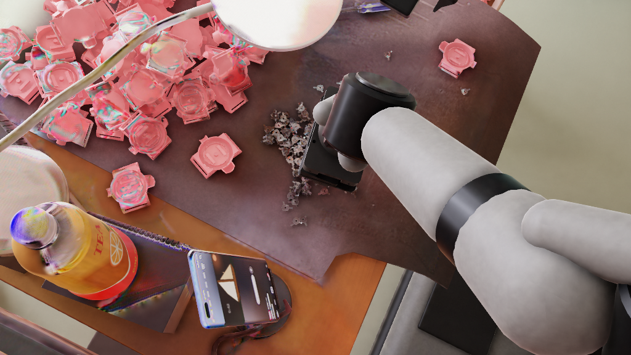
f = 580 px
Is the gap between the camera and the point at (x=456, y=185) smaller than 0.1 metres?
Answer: No.
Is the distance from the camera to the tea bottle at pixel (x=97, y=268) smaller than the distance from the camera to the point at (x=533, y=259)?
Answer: No.
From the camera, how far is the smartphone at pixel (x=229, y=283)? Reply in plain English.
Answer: About 0.576 metres from the camera.
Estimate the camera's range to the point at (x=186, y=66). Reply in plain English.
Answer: About 0.719 metres.
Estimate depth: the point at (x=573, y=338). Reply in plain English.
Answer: 0.277 metres, roughly.
